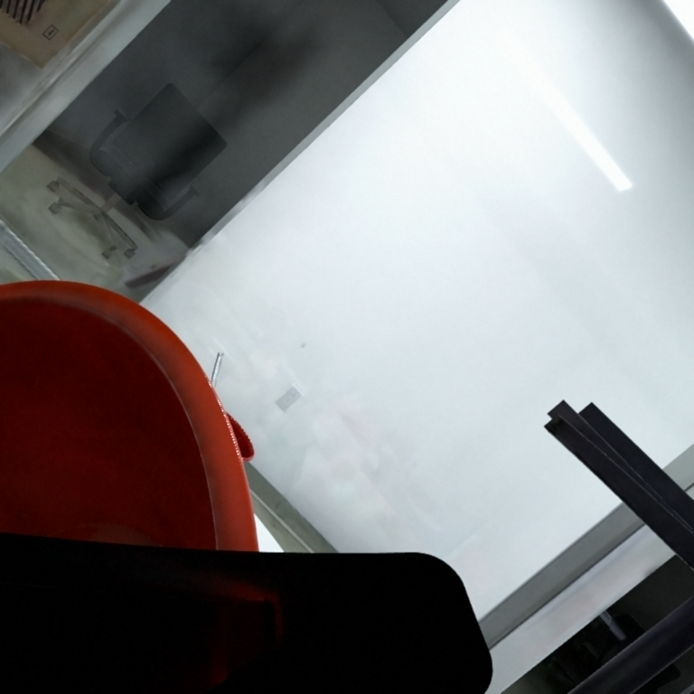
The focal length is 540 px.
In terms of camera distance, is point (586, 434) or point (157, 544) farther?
point (586, 434)

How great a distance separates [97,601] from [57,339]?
0.109 metres

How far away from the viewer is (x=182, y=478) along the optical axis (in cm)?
12.1

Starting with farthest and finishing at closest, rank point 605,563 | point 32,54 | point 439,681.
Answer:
point 605,563
point 32,54
point 439,681

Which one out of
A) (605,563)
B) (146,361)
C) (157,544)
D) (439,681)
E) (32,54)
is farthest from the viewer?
(605,563)

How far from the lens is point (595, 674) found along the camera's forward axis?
48.7 cm

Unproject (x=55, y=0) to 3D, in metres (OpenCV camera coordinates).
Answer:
(-0.311, -0.369, 0.575)

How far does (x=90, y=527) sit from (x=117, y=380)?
48 mm

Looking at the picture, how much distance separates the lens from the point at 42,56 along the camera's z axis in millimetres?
625

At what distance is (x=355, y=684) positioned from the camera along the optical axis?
0.022m

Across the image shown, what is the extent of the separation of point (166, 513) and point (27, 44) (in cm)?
67.3

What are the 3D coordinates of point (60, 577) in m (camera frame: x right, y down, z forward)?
(-0.010, 0.008, 0.019)

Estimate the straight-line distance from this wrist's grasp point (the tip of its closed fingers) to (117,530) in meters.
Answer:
0.076

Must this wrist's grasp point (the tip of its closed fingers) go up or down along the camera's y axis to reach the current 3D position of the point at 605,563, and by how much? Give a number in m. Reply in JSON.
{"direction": "down", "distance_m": 0.284}

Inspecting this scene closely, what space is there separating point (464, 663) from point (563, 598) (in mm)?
938

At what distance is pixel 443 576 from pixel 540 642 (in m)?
0.968

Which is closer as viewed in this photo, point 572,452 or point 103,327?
point 103,327

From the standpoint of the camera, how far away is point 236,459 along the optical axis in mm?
73

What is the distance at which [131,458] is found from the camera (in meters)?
0.133

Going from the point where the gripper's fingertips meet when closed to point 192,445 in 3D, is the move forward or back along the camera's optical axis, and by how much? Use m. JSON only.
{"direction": "forward", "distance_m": 0.030}

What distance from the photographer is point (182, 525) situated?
125 millimetres

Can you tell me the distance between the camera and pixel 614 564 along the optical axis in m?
0.807

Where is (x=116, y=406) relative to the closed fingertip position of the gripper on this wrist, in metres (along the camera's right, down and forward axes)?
(-0.039, -0.026, 0.051)

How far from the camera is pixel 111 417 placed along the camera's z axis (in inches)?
5.12

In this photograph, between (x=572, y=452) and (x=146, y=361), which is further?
(x=572, y=452)

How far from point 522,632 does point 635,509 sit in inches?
14.99

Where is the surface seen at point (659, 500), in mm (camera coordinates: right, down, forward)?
(378, 185, 652)
